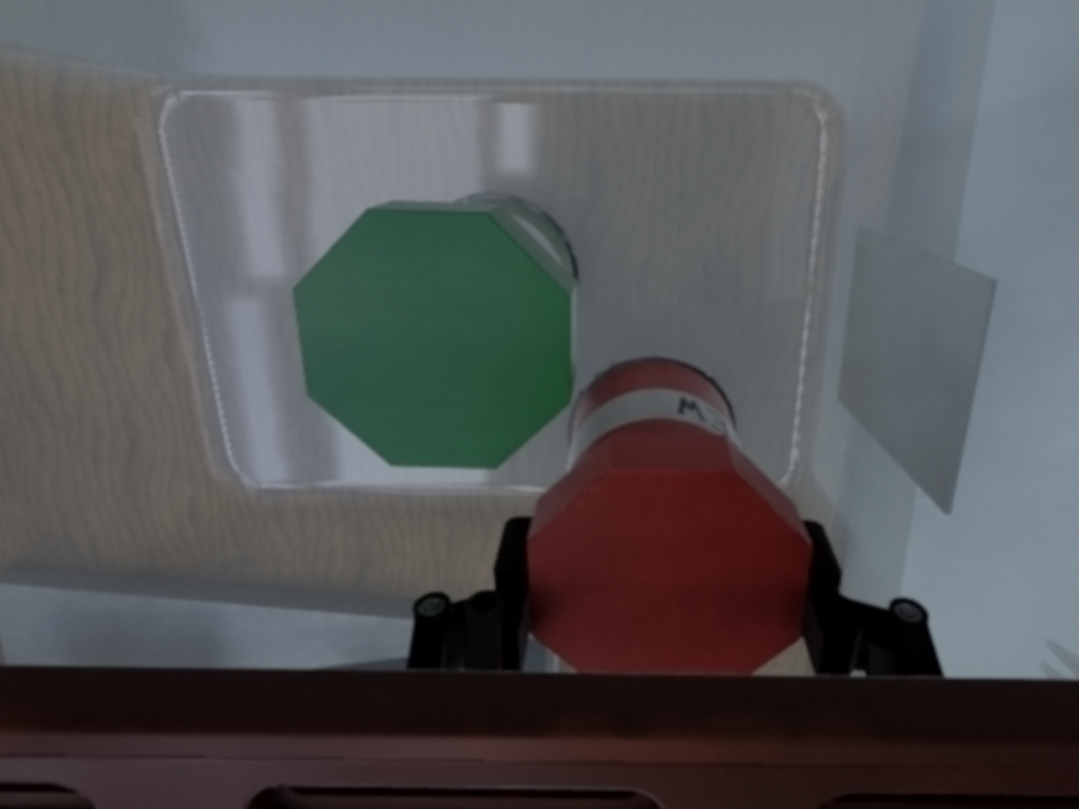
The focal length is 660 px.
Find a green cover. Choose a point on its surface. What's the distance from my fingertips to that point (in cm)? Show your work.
Where the fingertips would meet: at (663, 557), depth ≈ 15.8 cm
Green cover: at (417, 323), depth ≈ 14.3 cm
Forward = object depth - fingertip depth = 14.3 - 15.8 = -1.5 cm
Right of the fingertips ≈ -5.4 cm
Down from the fingertips ≈ -5.5 cm
Straight-line distance = √(forward² + right² + down²) = √((-1.5)² + (-5.4)² + (-5.5)²) = 7.9 cm
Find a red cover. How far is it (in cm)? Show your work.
Pixel: (669, 570)
Opposite edges: (527, 553), (811, 553)
Apparent span = 811 - 527 = 284 px
Real span ≈ 5.9 cm
Distance from the camera = focal length × real span / apparent span = 660 × 5.9 / 284 = 13.7 cm
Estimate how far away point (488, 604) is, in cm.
13.5
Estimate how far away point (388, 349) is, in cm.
14.5
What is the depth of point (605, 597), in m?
0.142
